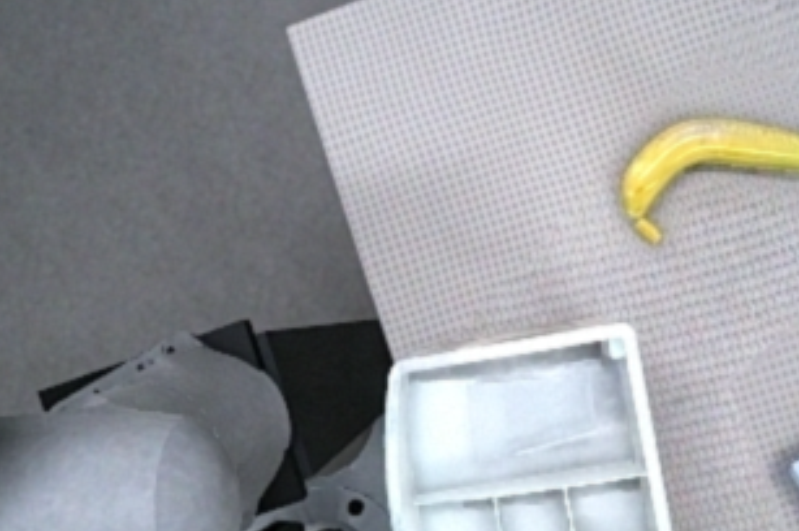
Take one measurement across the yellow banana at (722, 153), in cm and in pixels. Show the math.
True span ~ 15.1 cm
Edges: (622, 182), (796, 133)
Apparent span = sqrt((796 - 622)**2 + (182 - 133)**2) = 181 px
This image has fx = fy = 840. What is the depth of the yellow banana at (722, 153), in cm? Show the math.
Depth = focal length * true span / apparent span = 840 * 15.1 / 181 = 70.1 cm
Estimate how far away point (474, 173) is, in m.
0.759
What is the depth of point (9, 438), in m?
0.399
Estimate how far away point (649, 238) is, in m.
0.737
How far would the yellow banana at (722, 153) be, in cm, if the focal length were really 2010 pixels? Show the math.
Depth = focal length * true span / apparent span = 2010 * 15.1 / 181 = 167.7 cm
